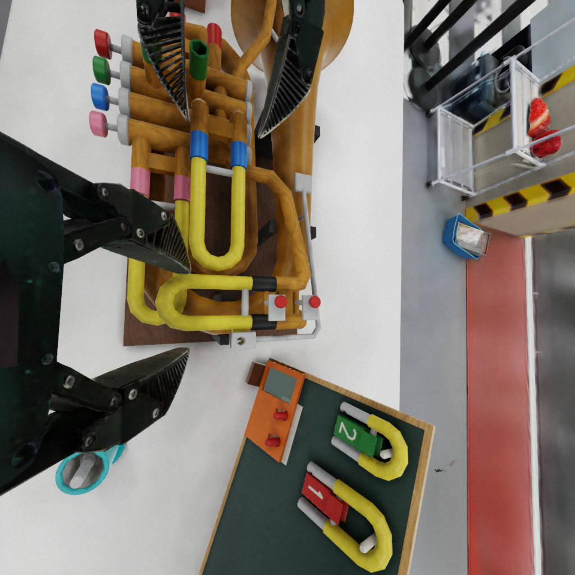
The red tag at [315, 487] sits 25.1 centimeters from the camera.
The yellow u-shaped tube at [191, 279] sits 19.9 centimeters from the camera.
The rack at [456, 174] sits 157.0 centimeters from the camera.
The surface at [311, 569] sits 23.6 centimeters from the camera.
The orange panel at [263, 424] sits 32.5 centimeters from the camera.
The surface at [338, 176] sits 45.5 centimeters from the camera.
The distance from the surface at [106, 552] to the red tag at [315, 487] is 25.8 centimeters.
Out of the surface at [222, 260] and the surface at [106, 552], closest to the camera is the surface at [222, 260].
